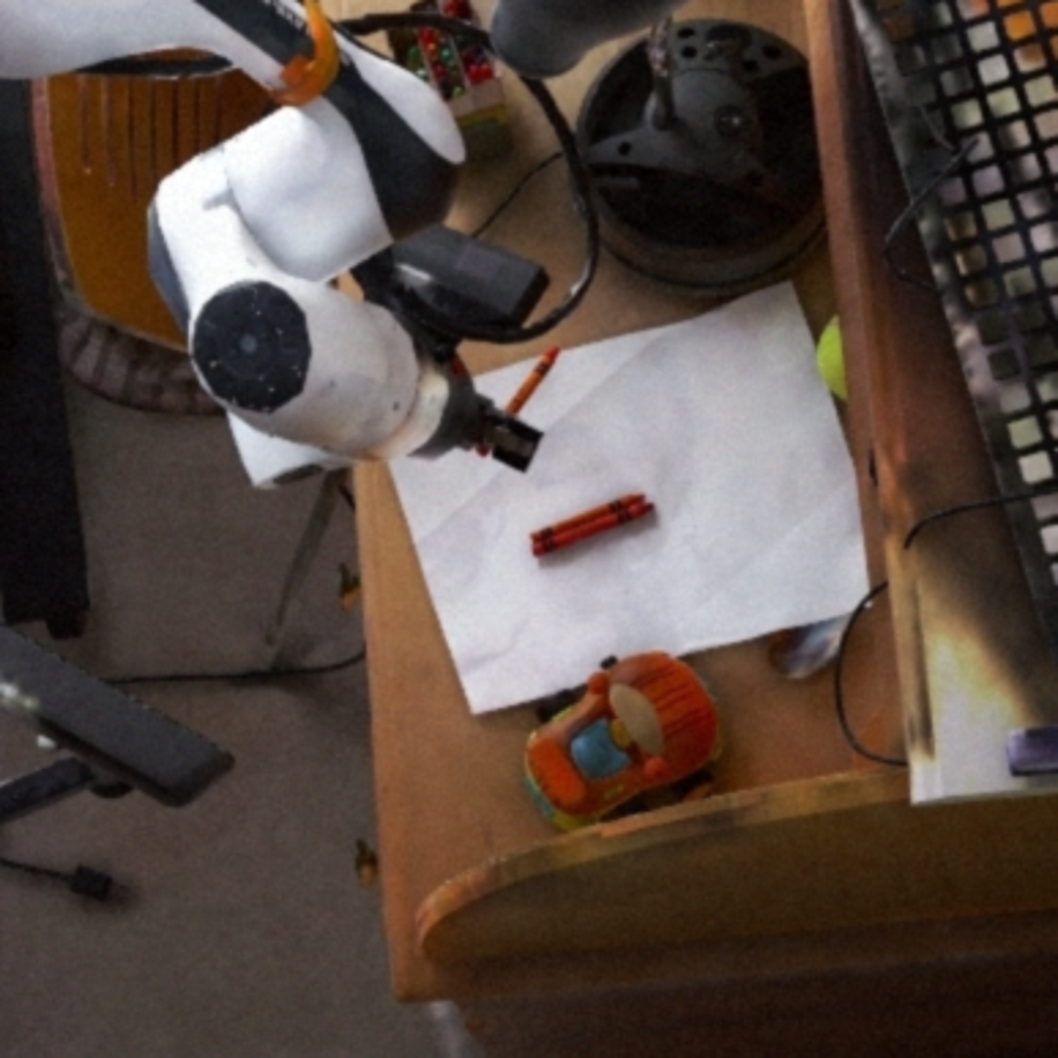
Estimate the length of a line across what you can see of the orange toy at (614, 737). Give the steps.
True size ≈ 12.0 cm
Opposite edges: (524, 760), (718, 712)
Apparent size = √((718 - 524)² + (760 - 712)²) = 200 px
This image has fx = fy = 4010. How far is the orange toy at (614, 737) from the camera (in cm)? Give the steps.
Distance = focal length × true size / apparent size = 4010 × 12.0 / 200 = 240.6 cm
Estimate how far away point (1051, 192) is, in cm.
204.1
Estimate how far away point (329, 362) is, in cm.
213.1
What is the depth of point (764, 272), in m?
2.50
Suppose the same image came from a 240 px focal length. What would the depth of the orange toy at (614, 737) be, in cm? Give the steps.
Distance = focal length × true size / apparent size = 240 × 12.0 / 200 = 14.4 cm
